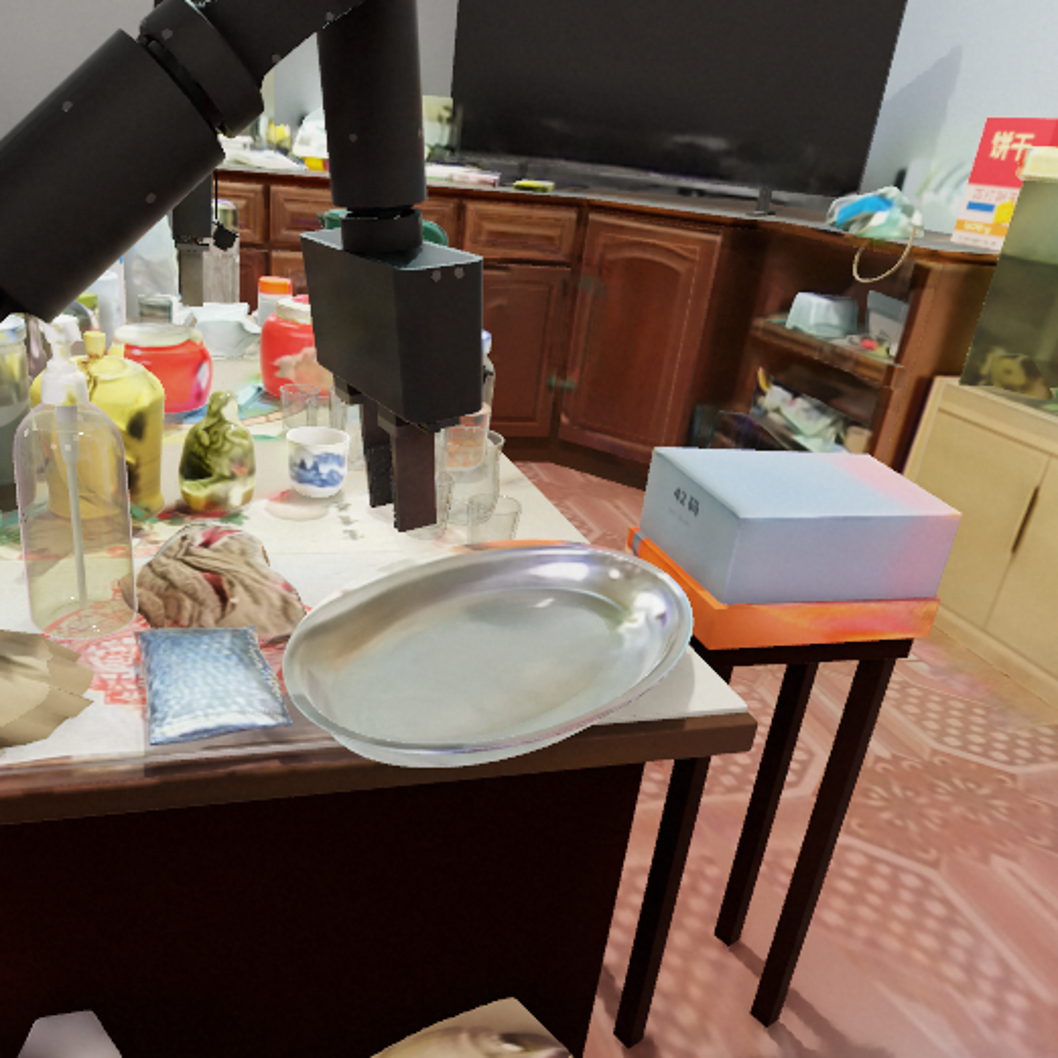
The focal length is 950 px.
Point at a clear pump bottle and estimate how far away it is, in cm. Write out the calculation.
Pixel: (59, 593)
Edge pixels: (65, 406), (84, 639)
Size in pixels = sqrt((84 - 65)**2 + (639 - 406)**2) = 234 px
Physical size ~ 16.0 cm
Depth = focal length * physical size / size in pixels = 950 * 16.0 / 234 = 65.0 cm
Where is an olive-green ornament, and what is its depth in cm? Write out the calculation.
Pixel: (212, 453)
Edge pixels: (217, 389), (217, 511)
Size in pixels = 511 - 389 = 122 px
Physical size ~ 11.2 cm
Depth = focal length * physical size / size in pixels = 950 * 11.2 / 122 = 87.2 cm
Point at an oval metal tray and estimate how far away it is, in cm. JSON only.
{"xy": [386, 679], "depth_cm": 64.8}
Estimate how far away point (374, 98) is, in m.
0.436
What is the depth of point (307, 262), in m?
0.532
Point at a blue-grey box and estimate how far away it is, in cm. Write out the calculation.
Pixel: (703, 522)
Edge pixels: (625, 545), (948, 557)
Size in pixels = sqrt((948 - 625)**2 + (557 - 545)**2) = 323 px
Physical size ~ 27.6 cm
Depth = focal length * physical size / size in pixels = 950 * 27.6 / 323 = 81.2 cm
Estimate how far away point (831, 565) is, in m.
0.787
